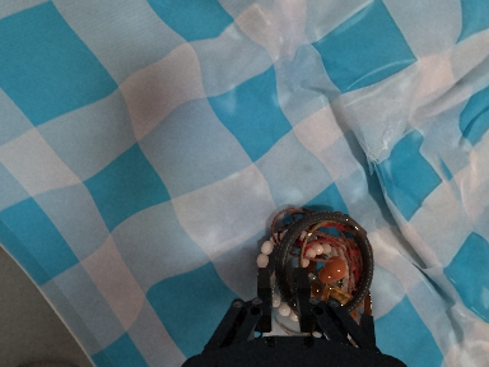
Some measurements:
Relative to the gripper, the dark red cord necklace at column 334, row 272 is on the right.
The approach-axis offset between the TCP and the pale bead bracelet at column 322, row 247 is 2.7 cm.
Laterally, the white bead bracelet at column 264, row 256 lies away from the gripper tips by 1.1 cm left.
